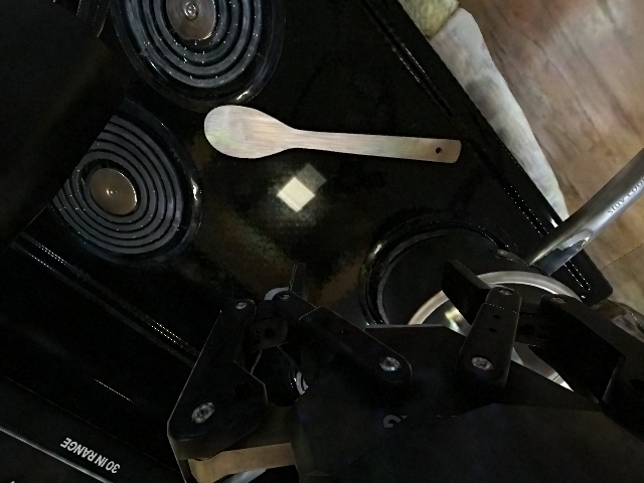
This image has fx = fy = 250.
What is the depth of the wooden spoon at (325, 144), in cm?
29.8
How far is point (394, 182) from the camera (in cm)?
32.0
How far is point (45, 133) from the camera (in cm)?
1.5
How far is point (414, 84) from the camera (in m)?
0.280
